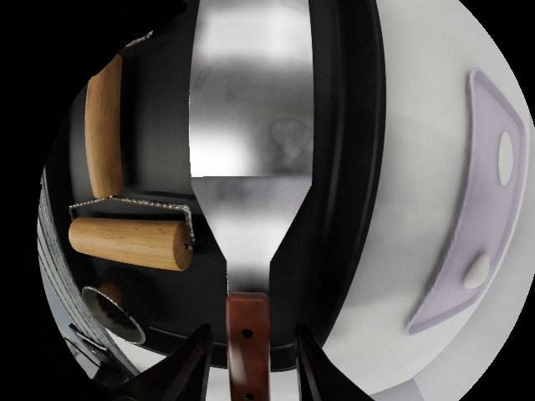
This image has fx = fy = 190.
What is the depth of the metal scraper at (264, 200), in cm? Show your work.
Physical size ≈ 5.7 cm
Edge pixels: (198, 200), (303, 200)
Size in pixels = 303 - 198 = 105 px
Depth = focal length · physical size / size in pixels = 190 · 5.7 / 105 = 10.3 cm
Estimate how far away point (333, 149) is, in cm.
10.1
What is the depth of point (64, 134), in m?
0.088
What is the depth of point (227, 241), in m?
0.093
